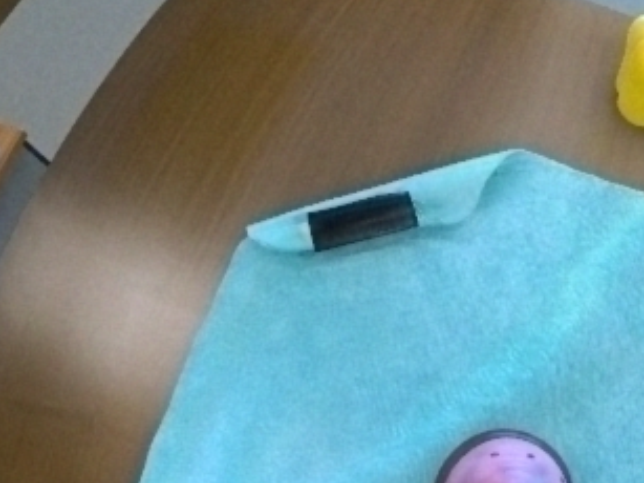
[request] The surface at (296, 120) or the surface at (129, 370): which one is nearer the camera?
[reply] the surface at (129, 370)
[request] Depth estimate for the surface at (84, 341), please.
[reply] ~24.8 cm
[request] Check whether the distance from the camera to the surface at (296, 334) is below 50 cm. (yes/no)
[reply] yes
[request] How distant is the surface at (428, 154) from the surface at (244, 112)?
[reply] ~10.0 cm
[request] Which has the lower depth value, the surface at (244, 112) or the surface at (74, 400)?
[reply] the surface at (74, 400)
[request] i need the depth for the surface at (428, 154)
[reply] ~25.2 cm
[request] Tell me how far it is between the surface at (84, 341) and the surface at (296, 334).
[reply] ~11.0 cm
